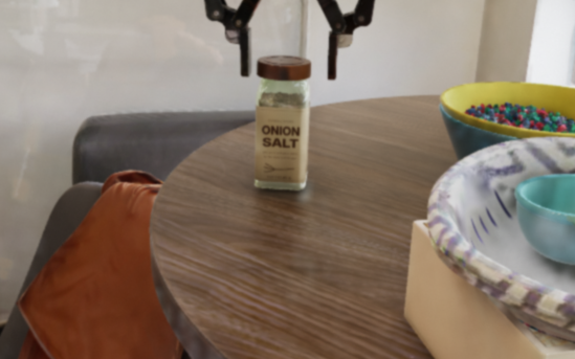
From where the picture was taken, the teal measuring scoop seen at (562, 230) is about 32.9 cm away.
The depth of the bottle seen at (287, 101) is 57.6 cm.
For the spot at (10, 140) versus the spot at (184, 271), the deeper object is the spot at (10, 140).
The spot at (184, 122) sits 187.0 cm from the camera.
The estimated depth of the spot at (60, 263) from the camera is 115.8 cm.
The real-world distance between the teal measuring scoop seen at (562, 230) and the bottle seen at (287, 101) is approximately 29.2 cm.
